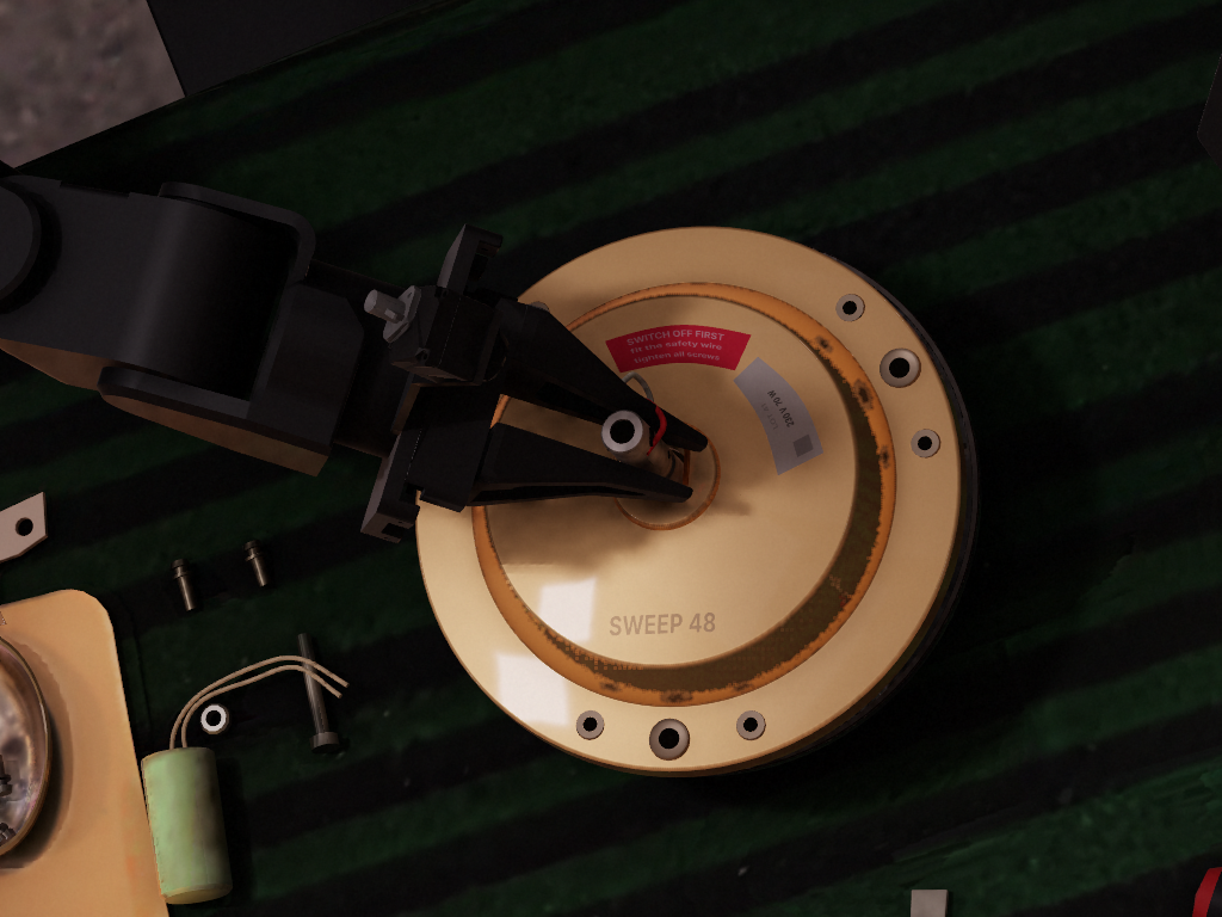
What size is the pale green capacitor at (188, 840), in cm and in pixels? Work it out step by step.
True size ≈ 5.7 cm
Opposite edges: (176, 748), (197, 902)
Size in pixels = √((197 - 176)² + (902 - 748)²) = 155 px
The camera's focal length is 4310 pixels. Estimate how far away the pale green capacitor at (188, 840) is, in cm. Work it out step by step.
Depth = focal length × true size / size in pixels = 4310 × 5.7 / 155 = 158.5 cm
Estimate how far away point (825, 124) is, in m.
1.609
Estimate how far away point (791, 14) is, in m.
1.623
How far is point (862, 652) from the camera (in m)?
1.480
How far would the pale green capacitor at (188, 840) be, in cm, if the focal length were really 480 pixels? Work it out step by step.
Depth = focal length × true size / size in pixels = 480 × 5.7 / 155 = 17.7 cm
